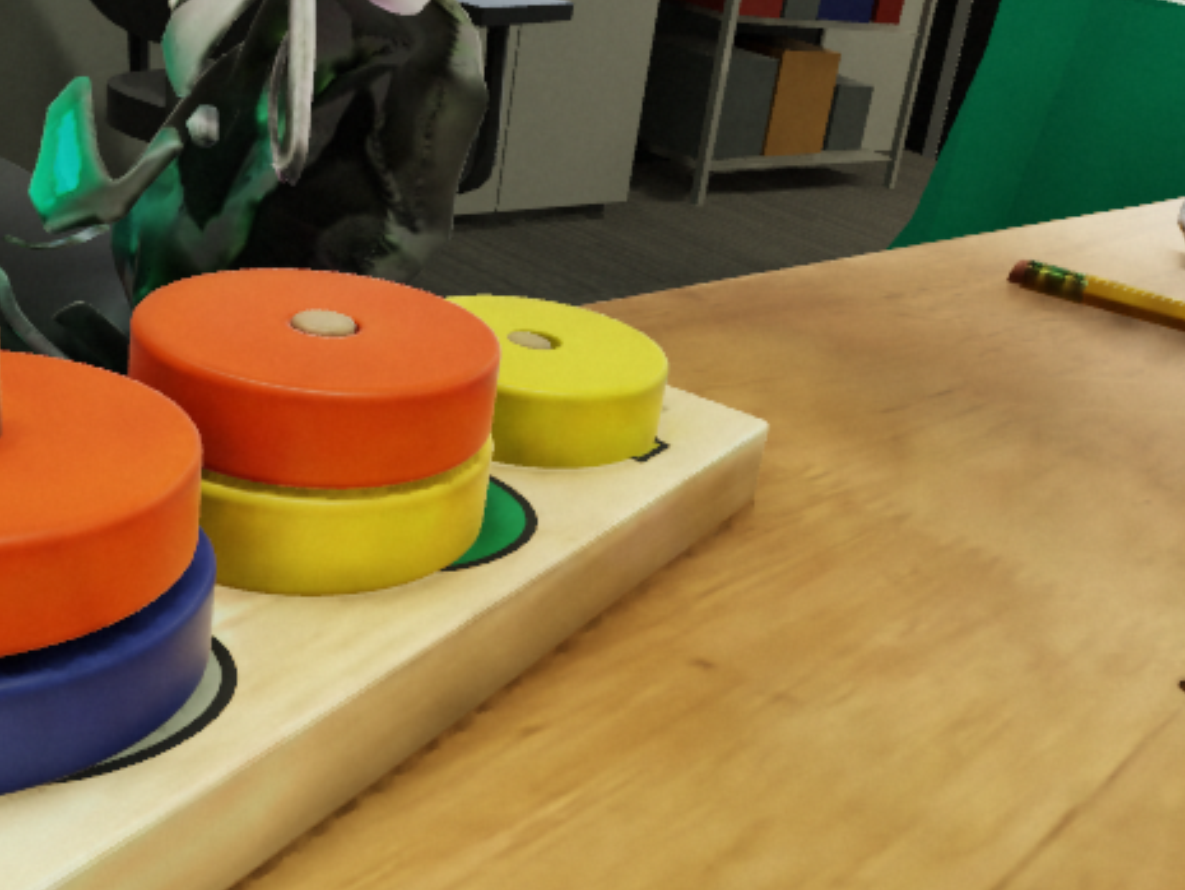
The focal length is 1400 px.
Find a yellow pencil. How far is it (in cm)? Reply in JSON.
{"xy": [1086, 286], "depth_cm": 34.8}
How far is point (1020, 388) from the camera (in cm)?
28.1
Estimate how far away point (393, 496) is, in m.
0.136
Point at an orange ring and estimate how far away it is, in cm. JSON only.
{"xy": [411, 416], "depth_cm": 13.4}
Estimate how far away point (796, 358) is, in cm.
27.0
